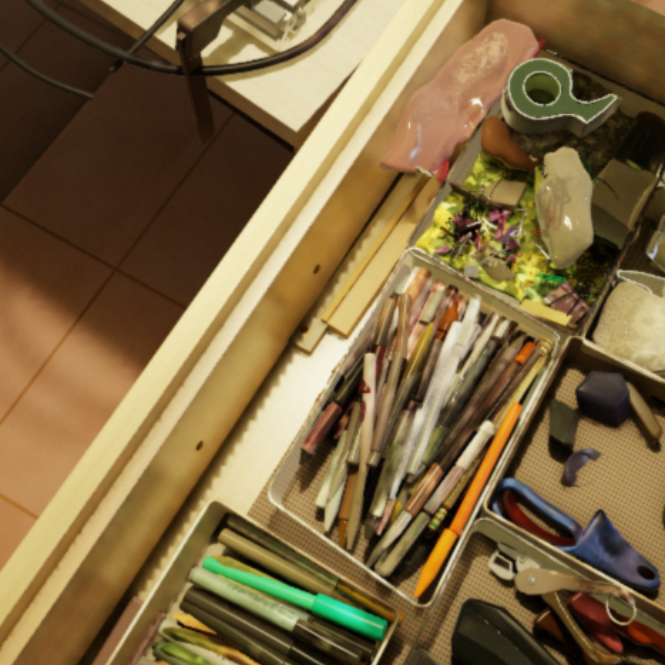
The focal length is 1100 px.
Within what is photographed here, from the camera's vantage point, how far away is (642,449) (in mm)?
846

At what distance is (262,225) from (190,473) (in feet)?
0.64

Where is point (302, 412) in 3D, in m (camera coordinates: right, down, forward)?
(-0.022, 0.061, 0.867)

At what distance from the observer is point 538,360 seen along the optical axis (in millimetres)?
835

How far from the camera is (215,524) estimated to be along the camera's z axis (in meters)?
0.83

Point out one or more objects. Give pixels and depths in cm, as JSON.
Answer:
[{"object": "dark faceted block", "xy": [613, 407], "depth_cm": 83.1}, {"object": "pink plastic bag", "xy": [494, 51], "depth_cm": 90.2}]

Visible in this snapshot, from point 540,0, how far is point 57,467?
40.35 inches

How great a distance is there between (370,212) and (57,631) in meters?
0.40

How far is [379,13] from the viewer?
0.94m

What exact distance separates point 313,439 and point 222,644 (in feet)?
0.50

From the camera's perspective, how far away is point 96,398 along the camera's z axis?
164.1 cm

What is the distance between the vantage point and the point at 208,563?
80.0cm

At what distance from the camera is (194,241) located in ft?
5.65

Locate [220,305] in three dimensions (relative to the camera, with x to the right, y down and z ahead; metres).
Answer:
(-0.073, -0.019, 0.733)

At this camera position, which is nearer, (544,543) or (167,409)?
(167,409)

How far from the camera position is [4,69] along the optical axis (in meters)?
1.84
